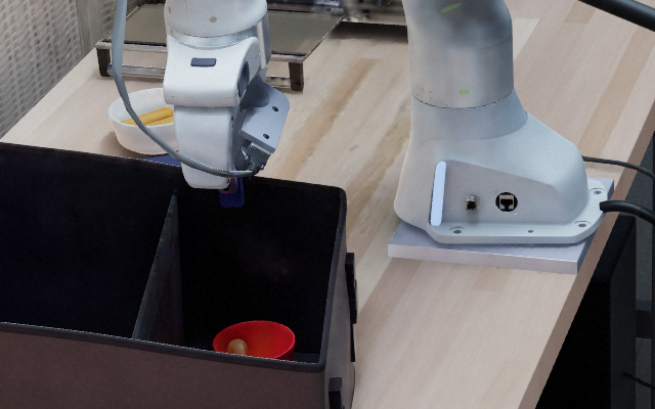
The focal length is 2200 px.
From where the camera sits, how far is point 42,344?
1827 millimetres

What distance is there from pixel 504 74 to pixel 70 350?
679mm

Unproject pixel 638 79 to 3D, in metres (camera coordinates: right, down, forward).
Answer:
(0.388, -0.157, 2.743)

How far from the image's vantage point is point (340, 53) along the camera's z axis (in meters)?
2.873

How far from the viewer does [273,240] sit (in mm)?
2110

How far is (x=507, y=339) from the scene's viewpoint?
219.0 cm

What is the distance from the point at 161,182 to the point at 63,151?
99mm

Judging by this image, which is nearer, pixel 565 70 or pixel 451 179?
pixel 451 179

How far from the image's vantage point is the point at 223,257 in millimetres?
2131

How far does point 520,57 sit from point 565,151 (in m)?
0.489

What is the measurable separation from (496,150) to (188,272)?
37.9cm

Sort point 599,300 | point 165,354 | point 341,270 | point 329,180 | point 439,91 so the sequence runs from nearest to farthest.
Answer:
1. point 165,354
2. point 341,270
3. point 439,91
4. point 329,180
5. point 599,300

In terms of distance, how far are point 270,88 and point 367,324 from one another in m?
0.388

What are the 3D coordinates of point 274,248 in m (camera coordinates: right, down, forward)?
(-0.051, 0.043, 2.114)

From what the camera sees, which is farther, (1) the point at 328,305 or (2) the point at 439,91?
(2) the point at 439,91

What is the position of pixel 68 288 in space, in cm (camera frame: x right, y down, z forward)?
(-25.8, 8.4, 218.4)

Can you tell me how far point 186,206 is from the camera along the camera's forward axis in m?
2.110

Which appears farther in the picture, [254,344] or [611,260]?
[611,260]

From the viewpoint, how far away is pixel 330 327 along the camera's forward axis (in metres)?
1.848

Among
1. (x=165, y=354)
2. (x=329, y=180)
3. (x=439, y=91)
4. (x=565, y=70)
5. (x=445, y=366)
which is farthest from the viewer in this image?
(x=565, y=70)

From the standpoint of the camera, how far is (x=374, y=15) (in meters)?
2.877

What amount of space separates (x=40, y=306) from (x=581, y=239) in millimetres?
575

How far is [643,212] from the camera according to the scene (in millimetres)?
2350
